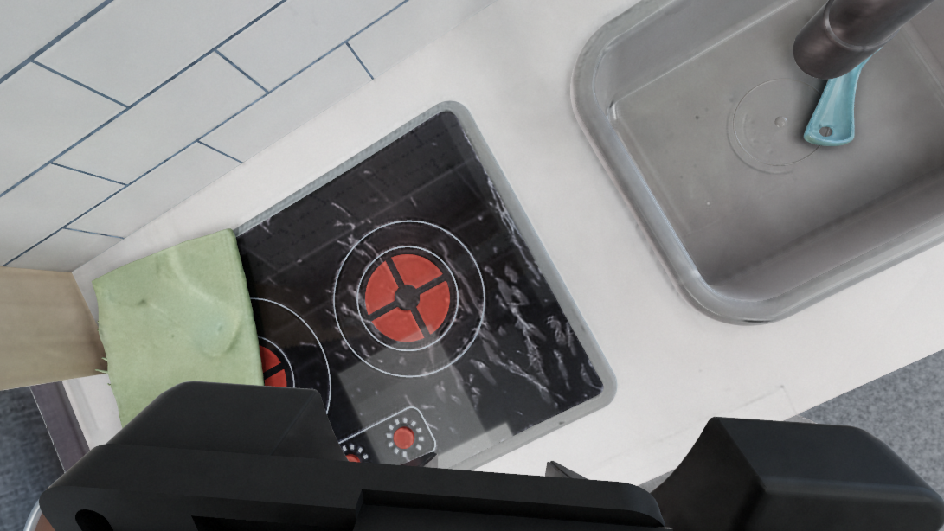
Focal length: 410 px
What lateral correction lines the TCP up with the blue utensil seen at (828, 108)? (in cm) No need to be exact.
I'd say 21 centimeters right.
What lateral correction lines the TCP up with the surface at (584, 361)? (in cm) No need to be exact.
I'd say 5 centimeters right.
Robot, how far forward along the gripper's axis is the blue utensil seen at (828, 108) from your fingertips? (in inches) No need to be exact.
Approximately 8 inches.
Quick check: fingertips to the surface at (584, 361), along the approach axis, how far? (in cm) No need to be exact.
Close to 8 centimeters.
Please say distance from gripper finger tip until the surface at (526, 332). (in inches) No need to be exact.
The fingertips are 3 inches from the surface at (526, 332).
